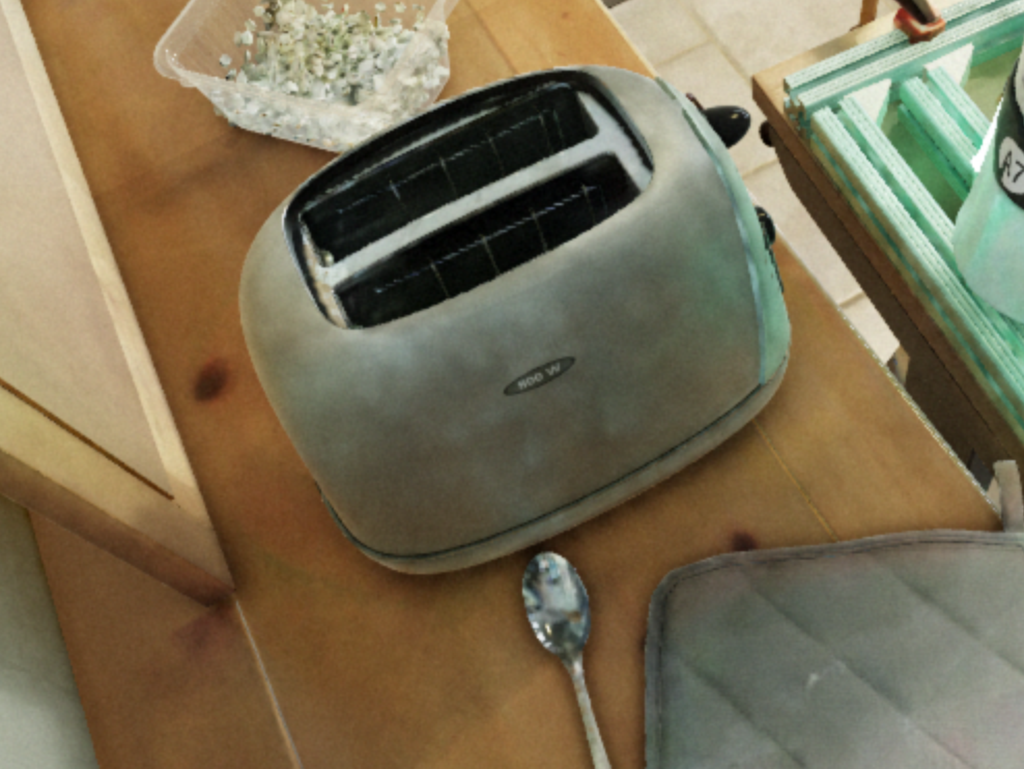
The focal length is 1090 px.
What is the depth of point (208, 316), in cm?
72.0
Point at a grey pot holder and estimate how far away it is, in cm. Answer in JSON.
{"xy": [896, 730], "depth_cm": 53.4}
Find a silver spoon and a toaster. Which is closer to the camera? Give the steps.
Silver spoon: pixel (558, 616), depth ≈ 59.2 cm
Toaster: pixel (515, 338), depth ≈ 47.3 cm
Depths: 47.3 < 59.2
Answer: toaster
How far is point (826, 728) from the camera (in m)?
0.538
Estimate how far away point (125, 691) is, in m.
0.611
